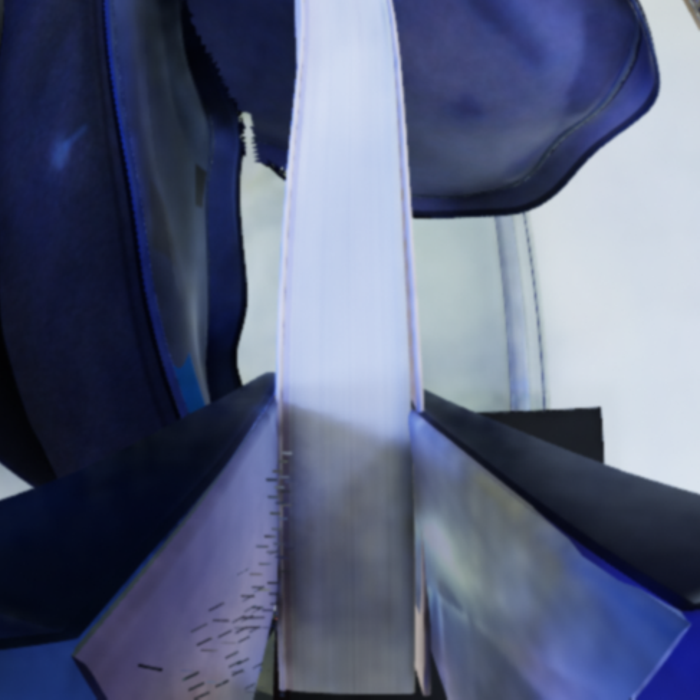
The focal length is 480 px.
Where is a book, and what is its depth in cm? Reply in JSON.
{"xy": [347, 49], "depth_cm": 7.9}
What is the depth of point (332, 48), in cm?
7.9
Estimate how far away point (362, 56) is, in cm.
7.8
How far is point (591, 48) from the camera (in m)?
0.183
